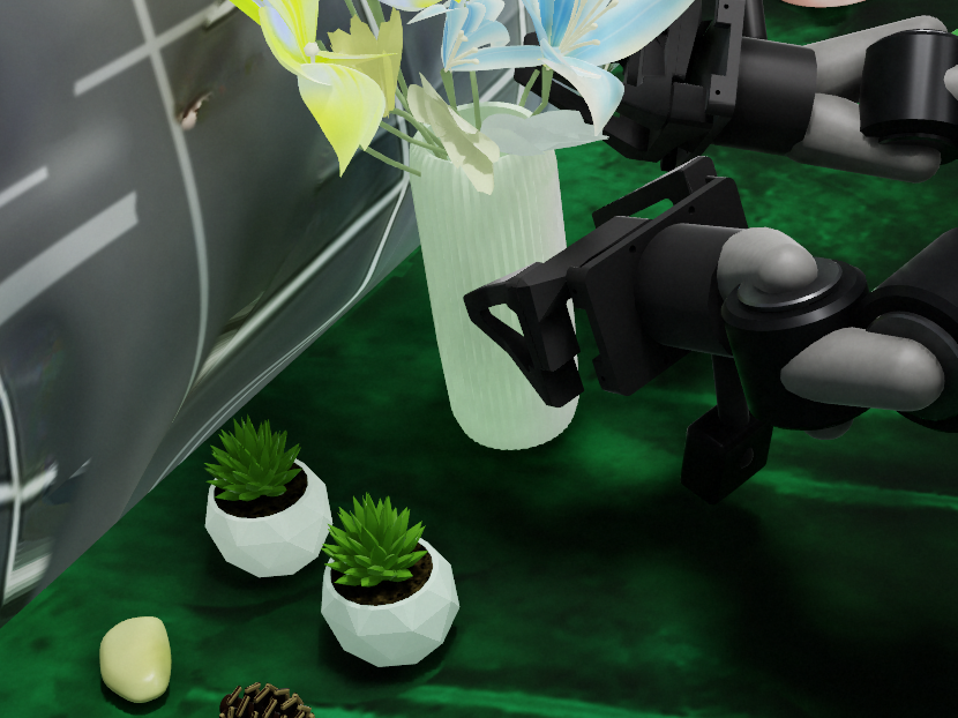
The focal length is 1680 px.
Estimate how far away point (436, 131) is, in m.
0.739
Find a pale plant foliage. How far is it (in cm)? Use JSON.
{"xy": [551, 122], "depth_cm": 78.5}
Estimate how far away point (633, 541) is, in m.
0.833
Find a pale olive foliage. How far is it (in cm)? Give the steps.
Position in the image: (462, 151)
Opposite edges: (411, 84), (493, 174)
Size in the image = √((493 − 411)² + (174 − 84)²) = 122 px
Actual size ≈ 5.7 cm
Distance = focal length × actual size / size in the image = 1680 × 5.7 / 122 = 78.5 cm
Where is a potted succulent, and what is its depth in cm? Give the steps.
Position in the image: (282, 500)
Opposite edges: (218, 435), (304, 566)
Size in the image = √((304 − 218)² + (566 − 435)²) = 157 px
Actual size ≈ 8.1 cm
Distance = focal length × actual size / size in the image = 1680 × 8.1 / 157 = 86.7 cm
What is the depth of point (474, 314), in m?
0.824
